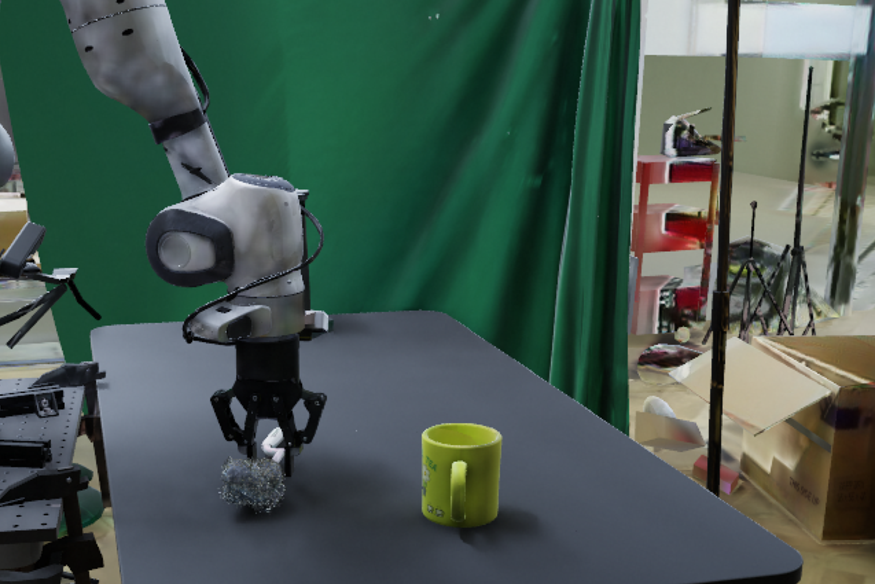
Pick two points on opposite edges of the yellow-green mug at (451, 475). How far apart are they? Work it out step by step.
Physical size ≈ 8.4 cm
Endpoints: (423, 475), (499, 475)
Size in pixels = 499 - 423 = 76 px
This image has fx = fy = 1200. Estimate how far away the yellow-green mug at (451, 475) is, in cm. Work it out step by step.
Depth = focal length · physical size / size in pixels = 1200 · 8.4 / 76 = 132.6 cm
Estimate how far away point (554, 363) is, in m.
2.291
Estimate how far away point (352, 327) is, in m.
2.254
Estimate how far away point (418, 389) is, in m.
1.845
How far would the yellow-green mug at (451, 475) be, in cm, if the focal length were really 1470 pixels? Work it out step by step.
Depth = focal length · physical size / size in pixels = 1470 · 8.4 / 76 = 162.5 cm
